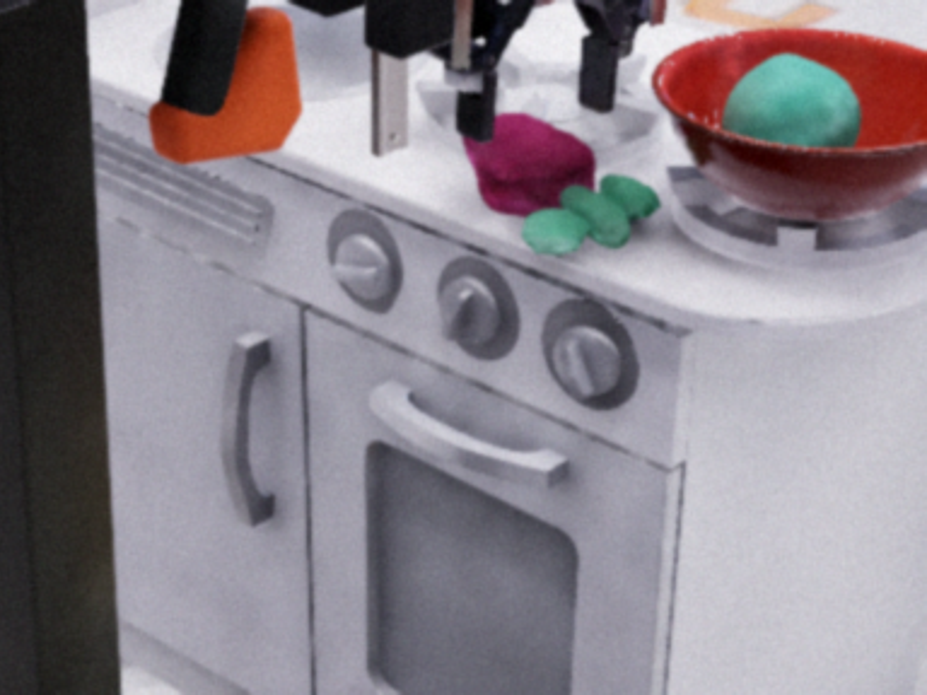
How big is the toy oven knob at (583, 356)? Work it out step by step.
Physical size ≈ 3.6 cm
Edge pixels: (566, 330), (606, 390)
Apparent size = √((606 − 566)² + (390 − 330)²) = 72 px
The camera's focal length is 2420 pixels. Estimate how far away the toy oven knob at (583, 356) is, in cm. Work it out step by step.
Depth = focal length × physical size / apparent size = 2420 × 3.6 / 72 = 121.0 cm
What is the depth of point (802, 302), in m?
1.147
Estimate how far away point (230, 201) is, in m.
1.354
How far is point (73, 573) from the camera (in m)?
1.144
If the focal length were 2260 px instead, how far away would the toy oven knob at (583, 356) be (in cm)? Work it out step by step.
Depth = focal length × physical size / apparent size = 2260 × 3.6 / 72 = 113.0 cm
